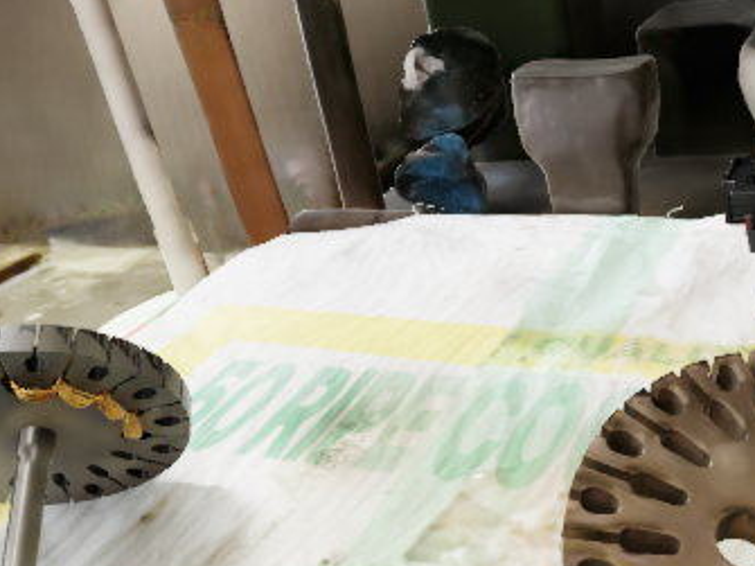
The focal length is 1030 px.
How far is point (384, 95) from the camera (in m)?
1.445
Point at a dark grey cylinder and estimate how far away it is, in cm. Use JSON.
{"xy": [343, 93], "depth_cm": 89.3}
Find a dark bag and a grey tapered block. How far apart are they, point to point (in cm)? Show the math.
Dark bag: at (463, 64), depth ≈ 92.2 cm
Grey tapered block: at (571, 118), depth ≈ 73.0 cm
Difference in the image plane ≈ 10.4 cm
Depth difference = 92.2 - 73.0 = 19.2 cm
Straight-line distance = sqrt(difference in the image plane^2 + depth difference^2) = sqrt(10.4^2 + 19.2^2) = 21.8 cm
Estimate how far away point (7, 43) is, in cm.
171.1
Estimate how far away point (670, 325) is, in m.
0.549
